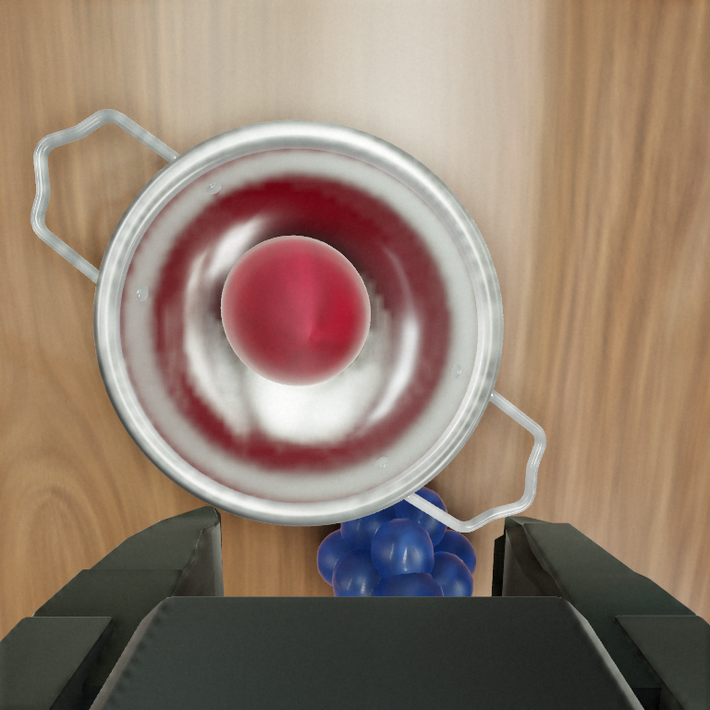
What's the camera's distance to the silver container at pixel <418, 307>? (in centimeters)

14.6 cm

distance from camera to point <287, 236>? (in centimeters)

14.2 cm

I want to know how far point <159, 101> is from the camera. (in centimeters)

14.2 cm

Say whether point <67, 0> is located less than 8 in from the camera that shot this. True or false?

true

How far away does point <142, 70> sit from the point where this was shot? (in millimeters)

140 mm

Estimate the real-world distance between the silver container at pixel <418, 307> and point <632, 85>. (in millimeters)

86 mm

